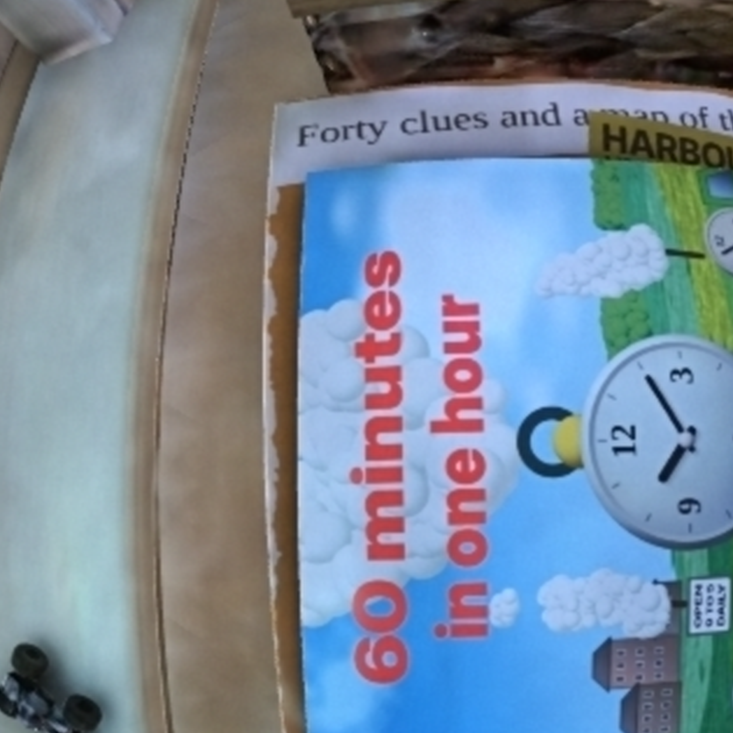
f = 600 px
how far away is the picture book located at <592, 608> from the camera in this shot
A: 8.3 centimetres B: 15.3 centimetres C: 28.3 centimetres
B

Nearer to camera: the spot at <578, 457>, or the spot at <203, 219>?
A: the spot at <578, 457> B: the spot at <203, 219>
A

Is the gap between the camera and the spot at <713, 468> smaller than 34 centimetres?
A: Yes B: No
A

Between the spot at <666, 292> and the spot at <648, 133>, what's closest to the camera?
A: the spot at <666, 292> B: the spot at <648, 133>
A

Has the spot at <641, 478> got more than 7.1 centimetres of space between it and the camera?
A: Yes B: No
A

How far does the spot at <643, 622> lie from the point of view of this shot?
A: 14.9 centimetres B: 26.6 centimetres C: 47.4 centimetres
A

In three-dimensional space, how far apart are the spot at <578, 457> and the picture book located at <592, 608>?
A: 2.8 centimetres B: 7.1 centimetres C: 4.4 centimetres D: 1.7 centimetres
C

